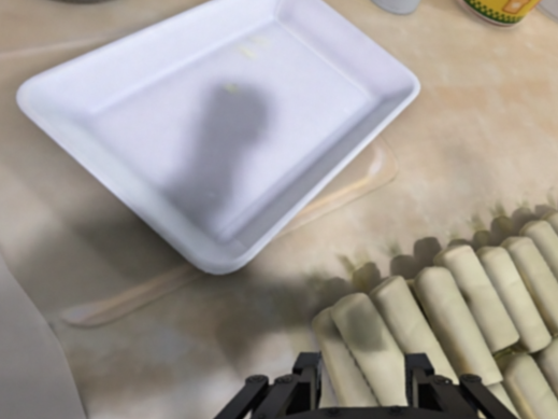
### Note to self: check how much farther the point at column 396, row 129 is from the camera than the point at column 467, row 295. Don't use digits.
One hundred four millimetres.

### What distance is the empty white tray at column 254, row 136 from the camera at? Don't use digits.
Three hundred four millimetres.

### Report the depth value at the point at column 271, row 136. Don't use digits.
Three hundred six millimetres.

### What's the 3D distance the point at column 467, row 295 to the empty white tray at column 254, row 136? Don't use digits.
One hundred eighty-nine millimetres.

### How big is the depth gap between the point at column 48, row 192 and the point at column 403, row 297? Don't use digits.
Fifty-two millimetres.

### Range to the point at column 60, row 154? Don't use digits.
Two hundred eighty-one millimetres.

